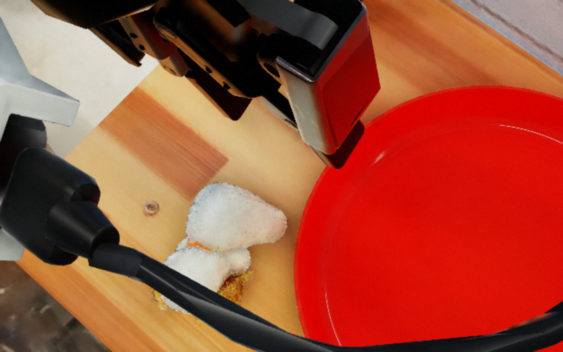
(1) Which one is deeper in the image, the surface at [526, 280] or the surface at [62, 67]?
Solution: The surface at [62, 67].
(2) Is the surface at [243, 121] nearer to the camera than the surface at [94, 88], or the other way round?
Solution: The surface at [243, 121].
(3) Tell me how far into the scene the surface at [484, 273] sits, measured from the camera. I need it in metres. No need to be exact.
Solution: 0.40 meters.
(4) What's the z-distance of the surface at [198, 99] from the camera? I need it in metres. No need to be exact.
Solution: 0.44 meters.
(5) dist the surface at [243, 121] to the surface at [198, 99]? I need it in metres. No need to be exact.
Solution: 0.03 meters.
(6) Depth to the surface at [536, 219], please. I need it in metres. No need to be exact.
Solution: 0.41 meters.
